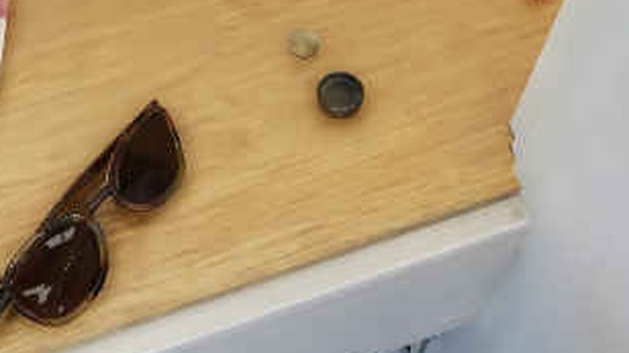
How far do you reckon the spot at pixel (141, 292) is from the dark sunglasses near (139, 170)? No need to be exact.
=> ~6 centimeters
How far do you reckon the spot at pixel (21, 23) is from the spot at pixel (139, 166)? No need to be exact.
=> ~12 centimeters
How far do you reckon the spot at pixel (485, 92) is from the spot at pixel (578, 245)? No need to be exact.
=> ~11 centimeters
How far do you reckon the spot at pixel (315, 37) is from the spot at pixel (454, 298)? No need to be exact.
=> ~17 centimeters
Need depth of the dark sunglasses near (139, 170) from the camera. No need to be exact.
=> ~69 centimeters
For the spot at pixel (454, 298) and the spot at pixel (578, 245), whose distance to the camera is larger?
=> the spot at pixel (454, 298)
